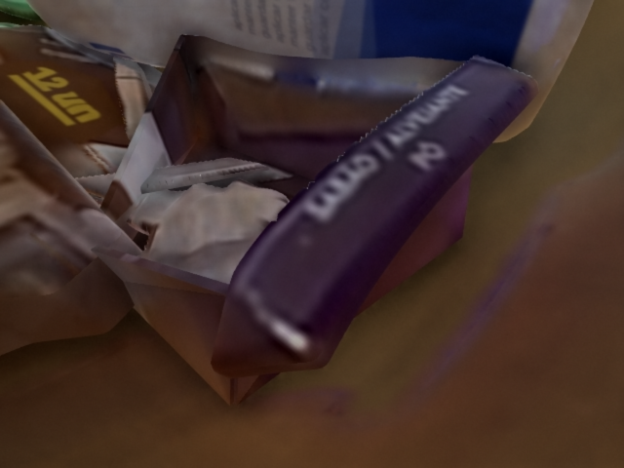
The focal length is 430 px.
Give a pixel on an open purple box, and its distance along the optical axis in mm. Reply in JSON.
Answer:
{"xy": [377, 149], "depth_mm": 71}

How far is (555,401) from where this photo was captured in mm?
65

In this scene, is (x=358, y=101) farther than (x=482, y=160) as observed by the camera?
No

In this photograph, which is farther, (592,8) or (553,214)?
(592,8)

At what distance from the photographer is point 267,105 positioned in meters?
0.142

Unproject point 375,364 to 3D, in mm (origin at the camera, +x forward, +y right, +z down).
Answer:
(94, 14, 28)

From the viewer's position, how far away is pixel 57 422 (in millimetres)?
86

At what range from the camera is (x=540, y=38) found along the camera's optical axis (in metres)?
0.093

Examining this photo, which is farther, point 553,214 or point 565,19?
point 553,214

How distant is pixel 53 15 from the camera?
15.3 centimetres

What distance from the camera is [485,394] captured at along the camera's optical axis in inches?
2.92

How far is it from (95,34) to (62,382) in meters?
0.121

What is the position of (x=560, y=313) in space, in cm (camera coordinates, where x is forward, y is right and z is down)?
(8.5, 4.9, 1.6)

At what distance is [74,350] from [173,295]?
44 millimetres

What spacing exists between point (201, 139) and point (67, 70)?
0.052 metres

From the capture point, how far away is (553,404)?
0.065m

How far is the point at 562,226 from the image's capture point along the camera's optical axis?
0.109 meters
